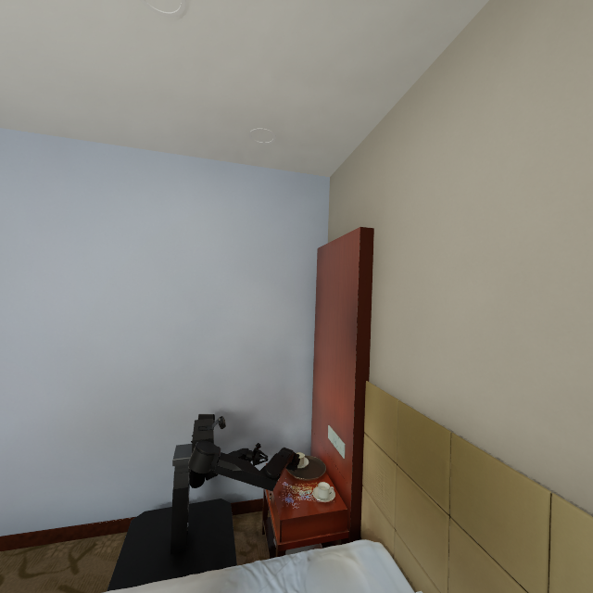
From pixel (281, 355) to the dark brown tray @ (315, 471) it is 0.83 m.
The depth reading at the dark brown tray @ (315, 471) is 1.94 m.
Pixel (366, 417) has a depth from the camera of 1.59 m.
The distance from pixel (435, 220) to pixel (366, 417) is 1.09 m.
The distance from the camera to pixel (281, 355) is 2.26 m.
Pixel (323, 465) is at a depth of 1.98 m.
